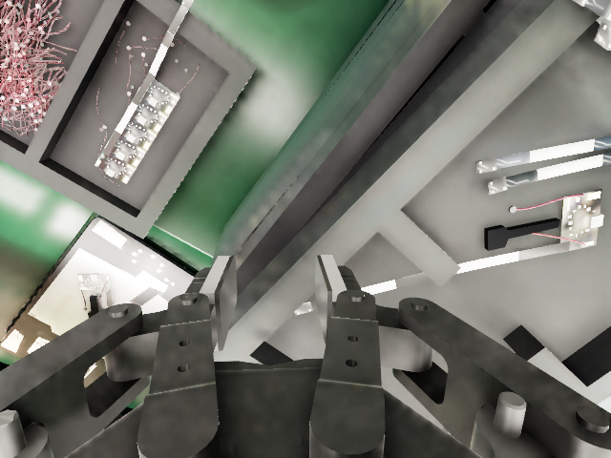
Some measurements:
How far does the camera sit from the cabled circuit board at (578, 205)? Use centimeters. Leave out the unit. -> 20.8
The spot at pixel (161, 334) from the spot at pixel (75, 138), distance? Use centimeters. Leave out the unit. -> 37.3
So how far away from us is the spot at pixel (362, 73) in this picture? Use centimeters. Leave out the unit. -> 28.3
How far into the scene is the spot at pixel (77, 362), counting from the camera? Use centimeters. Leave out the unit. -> 8.5
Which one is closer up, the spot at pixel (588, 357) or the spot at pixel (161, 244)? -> spot at pixel (588, 357)
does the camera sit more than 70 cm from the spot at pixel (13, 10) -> no
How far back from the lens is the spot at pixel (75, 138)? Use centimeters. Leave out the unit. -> 37.6
